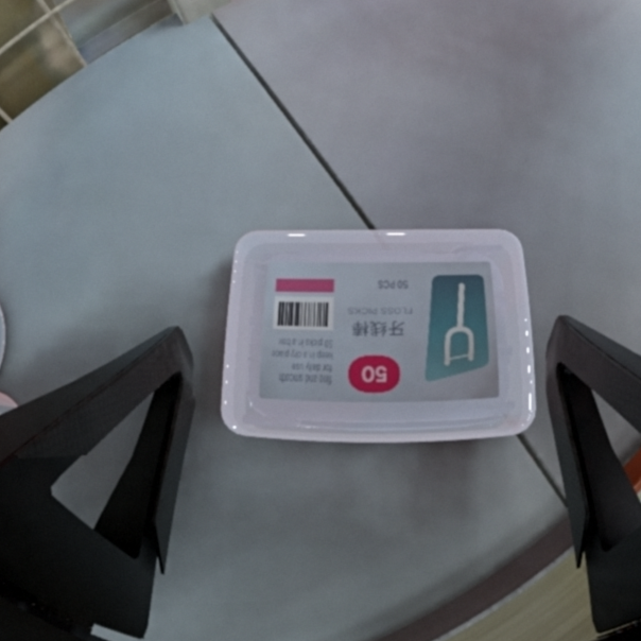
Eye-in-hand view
true distance the spot at pixel (425,334) to the plastic box at (397,371) - 1.2cm.
the plastic box at (397,371) distance to camera - 9.9cm.
depth at the spot at pixel (380,312) - 10.3cm.
the spot at pixel (401,321) vs the spot at pixel (24,465) farther - The spot at pixel (401,321).
viewer distance to the spot at pixel (344,396) - 10.0cm.
depth of the spot at pixel (425,334) - 10.0cm.
the spot at pixel (376,270) distance from viewpoint - 10.5cm.
